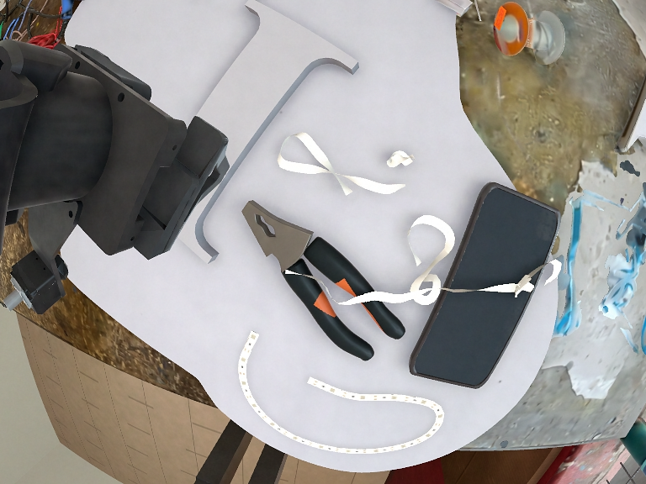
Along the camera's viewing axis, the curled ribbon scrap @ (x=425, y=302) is 0.236 m out.
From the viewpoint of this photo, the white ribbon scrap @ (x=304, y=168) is 0.243 m away.
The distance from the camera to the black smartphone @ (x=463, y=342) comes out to 0.243 m.
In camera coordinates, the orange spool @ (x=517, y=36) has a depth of 0.174 m.
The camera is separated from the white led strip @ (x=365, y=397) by 0.276 m.
